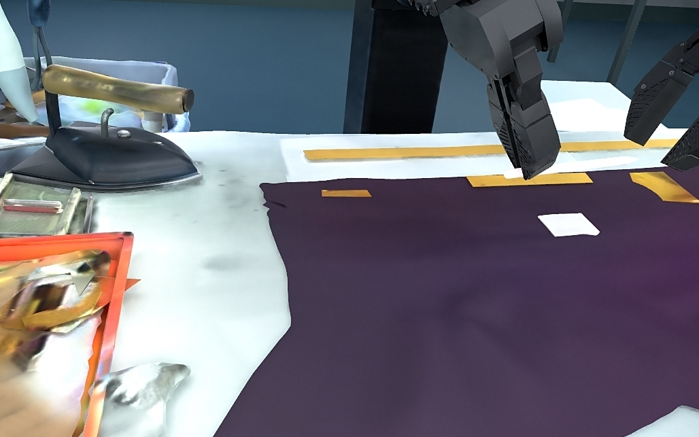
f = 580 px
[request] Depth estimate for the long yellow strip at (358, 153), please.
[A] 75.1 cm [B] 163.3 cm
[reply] [A] 75.1 cm
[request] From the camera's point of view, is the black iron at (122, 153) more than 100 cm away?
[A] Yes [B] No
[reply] [B] No
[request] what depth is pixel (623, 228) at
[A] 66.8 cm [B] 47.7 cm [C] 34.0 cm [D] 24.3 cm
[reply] [A] 66.8 cm
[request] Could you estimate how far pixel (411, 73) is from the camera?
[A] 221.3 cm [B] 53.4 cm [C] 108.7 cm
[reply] [C] 108.7 cm
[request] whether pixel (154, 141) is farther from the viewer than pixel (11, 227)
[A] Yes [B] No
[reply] [A] Yes
